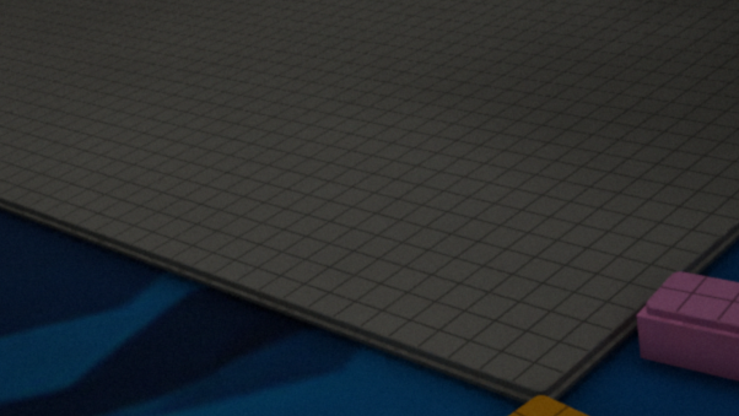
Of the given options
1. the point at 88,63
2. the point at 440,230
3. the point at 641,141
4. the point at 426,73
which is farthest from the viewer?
the point at 88,63

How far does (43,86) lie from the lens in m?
0.44

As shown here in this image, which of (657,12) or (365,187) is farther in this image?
(657,12)

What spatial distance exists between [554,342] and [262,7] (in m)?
0.26

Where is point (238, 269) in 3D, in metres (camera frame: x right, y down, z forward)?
(-0.030, 0.014, 0.301)

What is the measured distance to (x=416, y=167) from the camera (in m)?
0.33

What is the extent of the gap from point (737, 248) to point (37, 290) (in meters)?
0.17

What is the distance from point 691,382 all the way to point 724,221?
5.3cm

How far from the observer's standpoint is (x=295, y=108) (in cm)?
38.4

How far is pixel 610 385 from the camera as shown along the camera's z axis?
0.24 meters

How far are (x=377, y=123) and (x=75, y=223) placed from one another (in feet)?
0.28

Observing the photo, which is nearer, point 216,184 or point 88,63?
point 216,184

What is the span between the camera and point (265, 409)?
0.26m

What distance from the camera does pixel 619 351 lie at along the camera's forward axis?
0.825 ft

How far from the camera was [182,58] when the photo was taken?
1.456 ft

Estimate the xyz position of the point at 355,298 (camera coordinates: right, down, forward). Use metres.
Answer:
(-0.003, 0.019, 0.279)

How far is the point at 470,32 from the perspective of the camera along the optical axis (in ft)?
1.36
